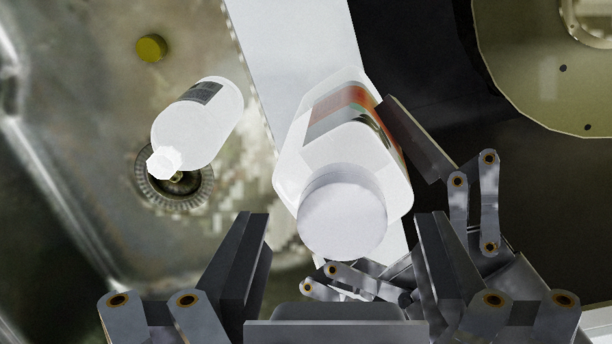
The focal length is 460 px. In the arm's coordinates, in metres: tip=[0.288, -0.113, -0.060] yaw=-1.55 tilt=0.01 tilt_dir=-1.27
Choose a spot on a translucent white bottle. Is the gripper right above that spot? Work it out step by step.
Translucent white bottle: at (189, 115)
Going straight down, the gripper lands at: (342, 224)
Offset right in the image ≈ -0.142 m
Offset up in the image ≈ -0.024 m (measured in the arm's xy plane; from this camera angle, the point appears above the landing spot)
Image right, in the arm's axes = (cos(yaw), sin(yaw)) = (cos(-1.55), sin(-1.55)) = (0.021, -1.000)
Image up, in the arm's axes = (-sin(yaw), cos(yaw)) = (1.000, 0.021)
Move = offset right × image right + offset up × image up = -0.142 × (0.021, -1.000) + (-0.024) × (1.000, 0.021) = (-0.027, 0.141) m
Goal = tip + move = (0.288, -0.113) + (-0.027, 0.141) = (0.261, 0.028) m
Length of the move = √((-0.027)² + 0.141²) = 0.144 m
Lined up (within 0.02 m)? 0.144 ≥ 0.02, so no
